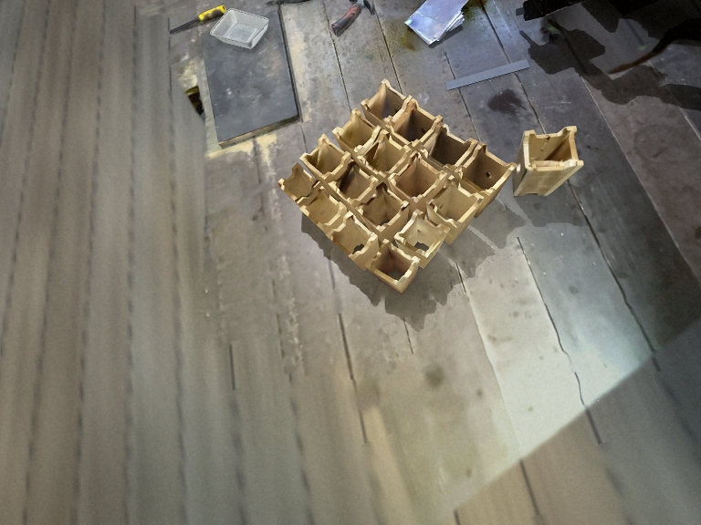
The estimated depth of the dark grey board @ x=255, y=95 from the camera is 1089 millimeters.
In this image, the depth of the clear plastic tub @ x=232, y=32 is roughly 1197 millimeters.
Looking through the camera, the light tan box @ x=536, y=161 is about 784 millimeters away.
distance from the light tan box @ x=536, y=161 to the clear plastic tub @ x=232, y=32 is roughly 1148 millimeters
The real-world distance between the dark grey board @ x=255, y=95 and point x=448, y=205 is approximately 757 millimeters.
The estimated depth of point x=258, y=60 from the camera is 1130 millimeters.
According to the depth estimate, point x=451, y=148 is 794 millimeters from the camera.
